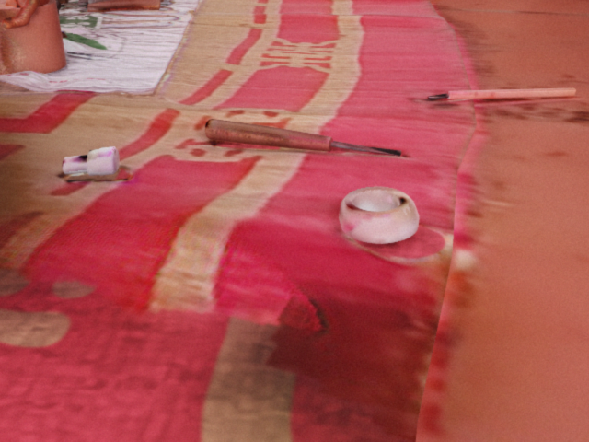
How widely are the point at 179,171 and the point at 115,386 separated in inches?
9.57

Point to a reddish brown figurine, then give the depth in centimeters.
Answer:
(4, 36), 72.2 centimeters

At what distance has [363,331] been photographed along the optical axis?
13.95 inches

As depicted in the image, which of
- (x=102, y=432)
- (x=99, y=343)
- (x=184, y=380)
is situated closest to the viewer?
(x=102, y=432)

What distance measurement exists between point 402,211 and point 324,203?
76 millimetres

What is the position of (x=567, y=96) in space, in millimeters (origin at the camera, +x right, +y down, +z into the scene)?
(282, -129, 704)

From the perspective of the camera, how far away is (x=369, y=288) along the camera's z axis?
0.390 meters

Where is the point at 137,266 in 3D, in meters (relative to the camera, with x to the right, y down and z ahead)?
(-0.093, 0.027, 0.411)

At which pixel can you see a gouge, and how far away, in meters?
[235,131], 0.577 meters

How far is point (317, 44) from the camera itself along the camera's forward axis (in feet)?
2.983

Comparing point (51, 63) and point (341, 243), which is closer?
point (341, 243)

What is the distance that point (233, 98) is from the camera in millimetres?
706

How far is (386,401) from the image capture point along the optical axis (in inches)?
12.16

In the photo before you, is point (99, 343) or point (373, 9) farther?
point (373, 9)

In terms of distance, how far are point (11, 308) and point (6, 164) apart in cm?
21.2

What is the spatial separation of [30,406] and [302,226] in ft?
0.649

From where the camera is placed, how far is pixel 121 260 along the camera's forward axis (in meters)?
0.418

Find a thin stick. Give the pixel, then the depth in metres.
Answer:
(459, 93), 0.680 metres

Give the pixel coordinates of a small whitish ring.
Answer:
(366,216)

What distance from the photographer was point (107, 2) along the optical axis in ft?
3.431

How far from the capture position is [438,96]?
681mm
